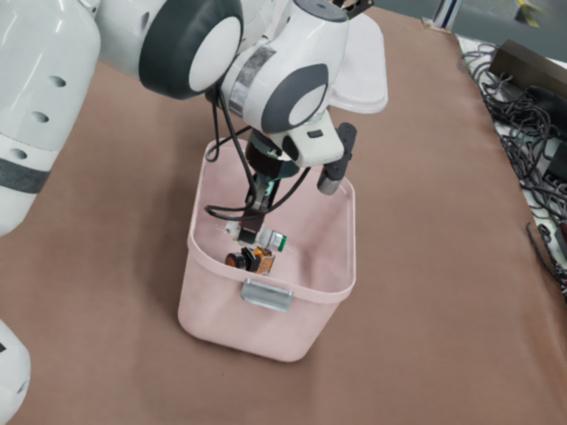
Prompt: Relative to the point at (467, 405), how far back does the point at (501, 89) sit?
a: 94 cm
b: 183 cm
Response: a

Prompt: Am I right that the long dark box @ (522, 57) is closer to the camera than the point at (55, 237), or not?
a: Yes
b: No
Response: b

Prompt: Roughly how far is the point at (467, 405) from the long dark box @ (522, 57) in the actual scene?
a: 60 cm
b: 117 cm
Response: b

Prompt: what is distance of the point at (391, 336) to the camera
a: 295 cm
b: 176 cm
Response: b

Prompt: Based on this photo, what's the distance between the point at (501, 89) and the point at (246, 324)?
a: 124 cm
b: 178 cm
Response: a

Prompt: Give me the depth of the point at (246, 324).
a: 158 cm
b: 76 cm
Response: a

